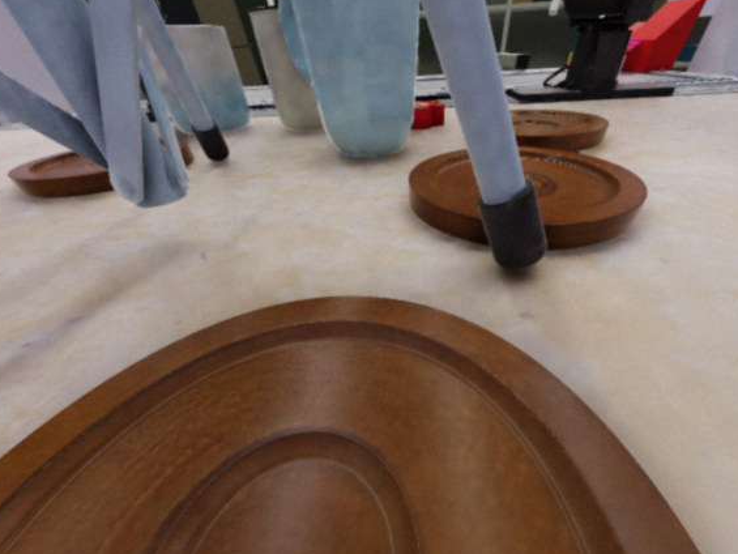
I'm trying to tell which is farther from the camera, the blue music stand at pixel (119, 0) or the red angular block at pixel (652, 52).
=> the red angular block
So how far away from us is the point at (203, 196) in this picture?
=> roughly 19.9 cm
What is the Euclidean distance between the point at (154, 260) and the blue music stand at pixel (119, 0)?
=> roughly 8.5 cm
Okay, the point at (235, 149) versus the point at (107, 362): which one's closer to the camera?
=> the point at (107, 362)
i need the depth for the point at (154, 260)
=> roughly 13.7 cm
Looking at this photo, is the point at (570, 422) or the point at (605, 306) farther from where the picture was taken?
=> the point at (605, 306)
